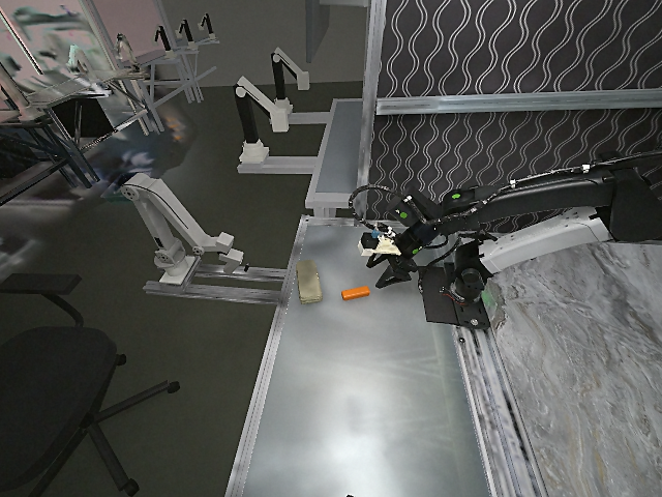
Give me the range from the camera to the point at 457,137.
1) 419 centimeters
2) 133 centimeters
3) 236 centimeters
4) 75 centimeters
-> 4)
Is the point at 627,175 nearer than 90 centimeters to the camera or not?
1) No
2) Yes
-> 2)
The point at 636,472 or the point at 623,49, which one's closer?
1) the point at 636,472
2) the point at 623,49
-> 1)
